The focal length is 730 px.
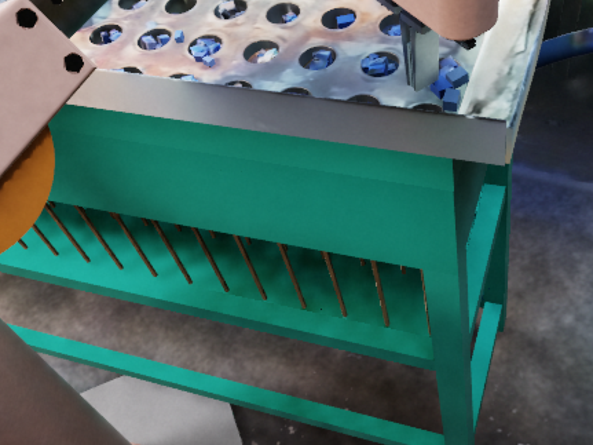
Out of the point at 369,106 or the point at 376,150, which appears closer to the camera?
the point at 369,106

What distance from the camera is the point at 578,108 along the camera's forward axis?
5.419 ft

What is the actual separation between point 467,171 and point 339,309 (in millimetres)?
360

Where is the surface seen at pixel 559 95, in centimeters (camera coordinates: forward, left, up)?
(168.7, -62.0, 29.9)

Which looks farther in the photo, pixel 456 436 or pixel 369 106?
pixel 456 436

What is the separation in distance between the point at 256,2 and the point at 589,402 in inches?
36.47

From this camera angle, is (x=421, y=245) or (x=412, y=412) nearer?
(x=421, y=245)

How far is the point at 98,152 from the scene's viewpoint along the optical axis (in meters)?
0.761

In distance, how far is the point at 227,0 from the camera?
73.5 cm

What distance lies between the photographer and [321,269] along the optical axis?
1011 millimetres

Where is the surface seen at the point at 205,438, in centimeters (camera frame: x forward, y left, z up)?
(133.2, 16.3, -39.0)

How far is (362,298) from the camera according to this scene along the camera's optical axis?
969mm

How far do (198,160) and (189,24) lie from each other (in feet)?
0.445

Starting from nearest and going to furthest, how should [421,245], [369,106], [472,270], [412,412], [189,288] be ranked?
[369,106] < [421,245] < [472,270] < [189,288] < [412,412]

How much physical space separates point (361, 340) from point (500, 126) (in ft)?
1.568

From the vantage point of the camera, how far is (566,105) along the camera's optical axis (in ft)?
5.461

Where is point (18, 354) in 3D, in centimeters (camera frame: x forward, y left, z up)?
(90.0, 33.4, -15.9)

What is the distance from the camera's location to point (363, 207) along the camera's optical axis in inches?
26.53

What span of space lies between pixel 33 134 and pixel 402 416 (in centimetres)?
119.3

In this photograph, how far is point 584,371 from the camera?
1.281 metres

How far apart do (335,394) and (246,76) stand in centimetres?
84.3

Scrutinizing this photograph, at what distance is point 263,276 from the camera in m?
1.024

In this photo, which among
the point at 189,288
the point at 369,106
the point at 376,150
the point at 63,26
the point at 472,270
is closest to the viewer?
the point at 63,26
